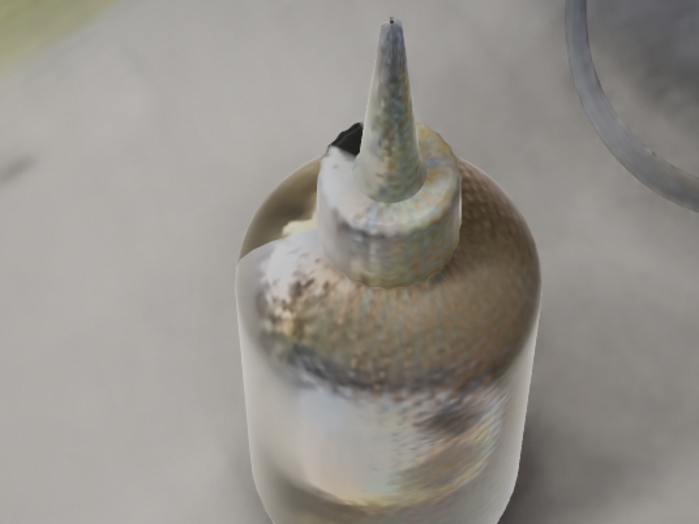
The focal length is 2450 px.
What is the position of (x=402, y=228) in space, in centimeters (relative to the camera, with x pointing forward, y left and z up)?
(44.0, -0.9, 0.6)

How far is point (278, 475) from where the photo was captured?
1.688 feet

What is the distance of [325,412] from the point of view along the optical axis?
1.543 ft

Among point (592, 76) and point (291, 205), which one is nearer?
point (291, 205)

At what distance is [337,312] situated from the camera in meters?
0.460

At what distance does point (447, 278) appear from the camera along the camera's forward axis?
461 mm

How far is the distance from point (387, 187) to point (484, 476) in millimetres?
92

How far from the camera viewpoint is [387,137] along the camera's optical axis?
1.403 ft

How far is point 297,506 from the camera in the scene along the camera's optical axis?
1.704 feet

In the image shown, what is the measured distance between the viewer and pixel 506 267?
468mm

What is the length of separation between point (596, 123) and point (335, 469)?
0.113 metres

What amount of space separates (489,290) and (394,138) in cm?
4.9

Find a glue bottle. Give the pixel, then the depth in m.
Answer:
(352,379), 0.462 m

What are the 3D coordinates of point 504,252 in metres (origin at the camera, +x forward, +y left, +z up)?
(0.469, -0.030, 0.002)

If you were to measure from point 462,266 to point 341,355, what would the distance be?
0.028 metres

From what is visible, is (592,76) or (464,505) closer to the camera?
(464,505)

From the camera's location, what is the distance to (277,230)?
1.548 feet

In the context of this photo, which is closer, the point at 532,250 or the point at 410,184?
the point at 410,184
